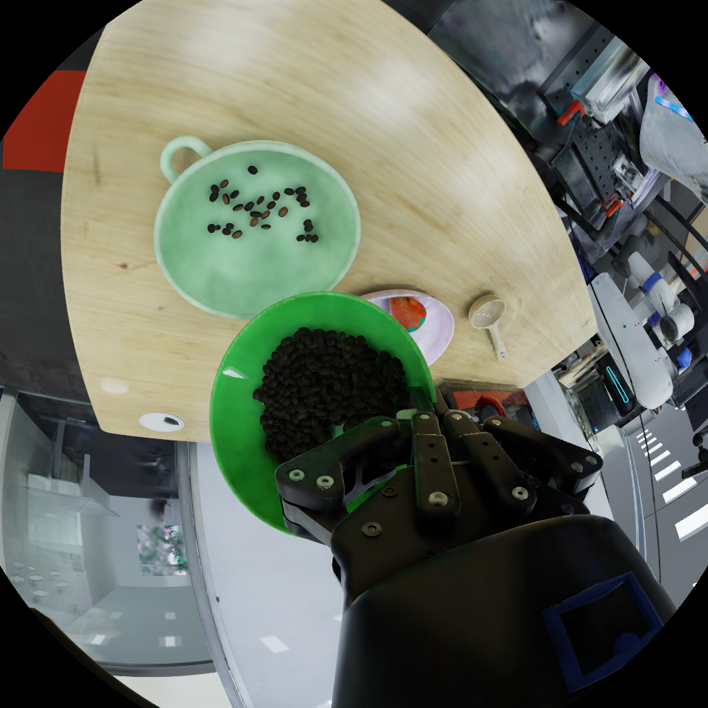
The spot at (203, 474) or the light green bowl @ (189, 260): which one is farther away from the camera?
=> The spot at (203, 474).
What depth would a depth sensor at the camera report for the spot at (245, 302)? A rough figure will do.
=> ~0.25 meters.
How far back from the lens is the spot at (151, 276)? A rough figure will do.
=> ~0.22 meters.
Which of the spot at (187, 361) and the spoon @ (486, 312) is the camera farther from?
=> The spoon @ (486, 312).
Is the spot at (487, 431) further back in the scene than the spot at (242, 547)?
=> No.
